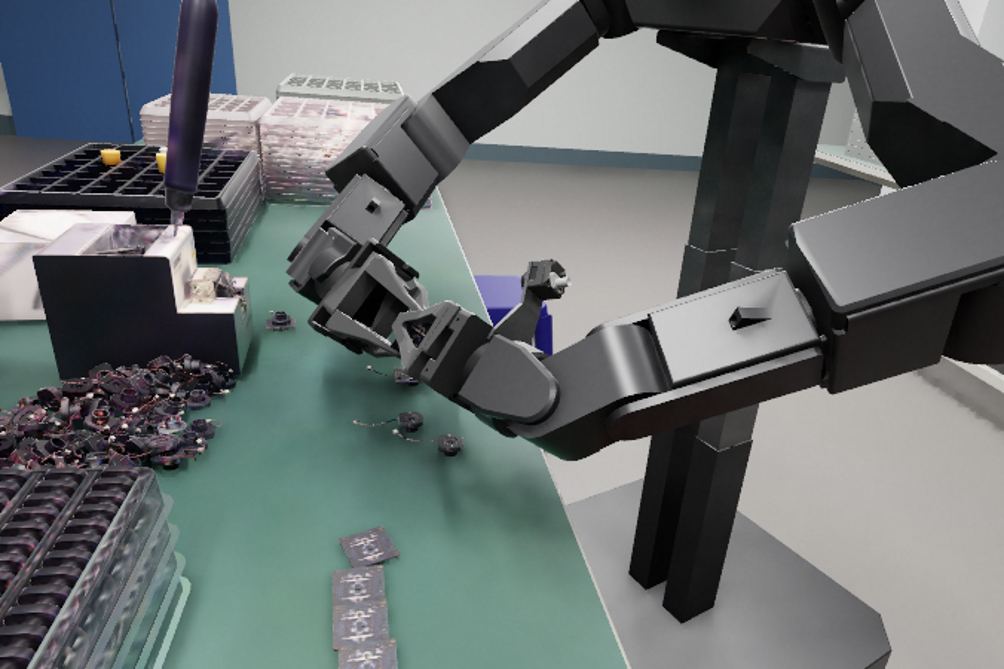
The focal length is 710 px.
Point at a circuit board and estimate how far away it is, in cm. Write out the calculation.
Position in the image: (369, 549)
Endpoints: (346, 555), (391, 539)
Apparent size = sqrt((391 - 346)^2 + (555 - 539)^2) = 48 px
True size ≈ 3.8 cm
Distance = focal length * true size / apparent size = 710 * 3.8 / 48 = 56.2 cm
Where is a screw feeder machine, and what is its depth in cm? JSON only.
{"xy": [150, 289], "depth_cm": 75.6}
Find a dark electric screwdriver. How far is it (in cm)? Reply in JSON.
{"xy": [183, 185], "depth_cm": 78.0}
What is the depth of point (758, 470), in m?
2.163
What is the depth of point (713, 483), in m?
1.109
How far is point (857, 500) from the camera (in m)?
2.068
